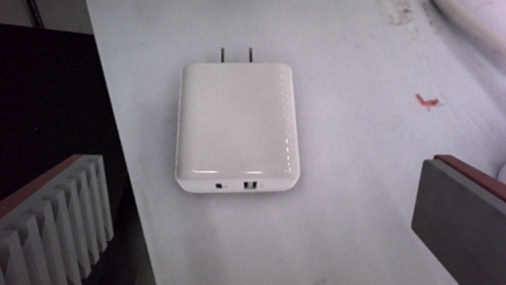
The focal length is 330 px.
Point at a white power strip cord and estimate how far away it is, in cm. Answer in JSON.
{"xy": [450, 6], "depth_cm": 17.4}
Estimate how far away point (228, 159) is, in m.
0.12
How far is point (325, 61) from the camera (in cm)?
17.0
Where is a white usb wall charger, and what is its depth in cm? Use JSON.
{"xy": [239, 148], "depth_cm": 12.1}
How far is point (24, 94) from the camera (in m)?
0.51
